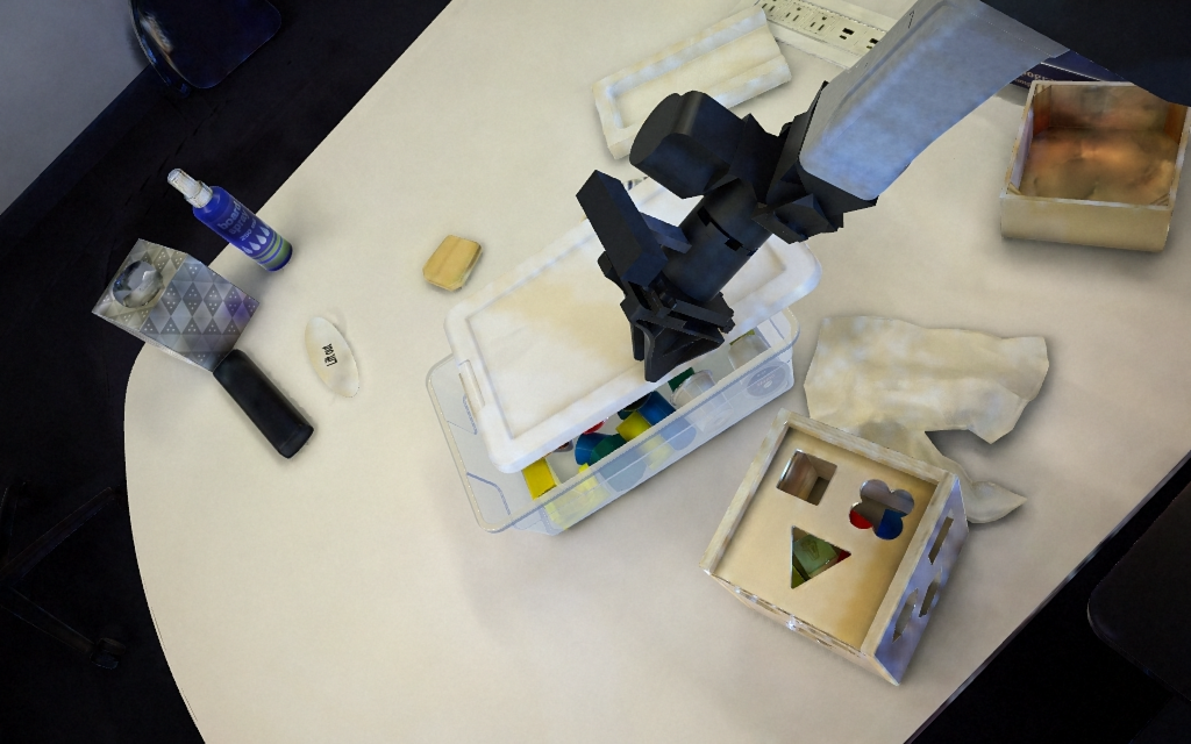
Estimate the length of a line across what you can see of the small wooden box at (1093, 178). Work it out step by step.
Actual size ~ 14.7 cm
Opposite edges: (1087, 245), (1103, 81)
Apparent size = sqrt((1103 - 1087)**2 + (245 - 81)**2) = 165 px
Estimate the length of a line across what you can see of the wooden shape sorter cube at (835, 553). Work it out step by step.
Actual size ~ 16.1 cm
Opposite edges: (795, 631), (890, 448)
Apparent size = sqrt((890 - 795)**2 + (631 - 448)**2) = 206 px
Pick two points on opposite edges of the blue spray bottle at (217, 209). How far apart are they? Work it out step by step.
Actual size ~ 19.2 cm
Opposite edges: (169, 173), (288, 262)
Apparent size = sqrt((288 - 169)**2 + (262 - 173)**2) = 149 px
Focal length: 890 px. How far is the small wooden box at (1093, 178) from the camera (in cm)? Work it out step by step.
Distance = focal length * actual size / apparent size = 890 * 14.7 / 165 = 79.3 cm
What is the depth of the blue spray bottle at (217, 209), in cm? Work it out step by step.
Distance = focal length * actual size / apparent size = 890 * 19.2 / 149 = 114.7 cm
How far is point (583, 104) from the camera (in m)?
1.146
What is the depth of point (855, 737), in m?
0.710
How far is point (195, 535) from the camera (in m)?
1.091
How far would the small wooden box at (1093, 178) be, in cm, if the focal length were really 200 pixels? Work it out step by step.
Distance = focal length * actual size / apparent size = 200 * 14.7 / 165 = 17.8 cm
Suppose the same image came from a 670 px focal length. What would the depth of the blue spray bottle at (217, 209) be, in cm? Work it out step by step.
Distance = focal length * actual size / apparent size = 670 * 19.2 / 149 = 86.3 cm
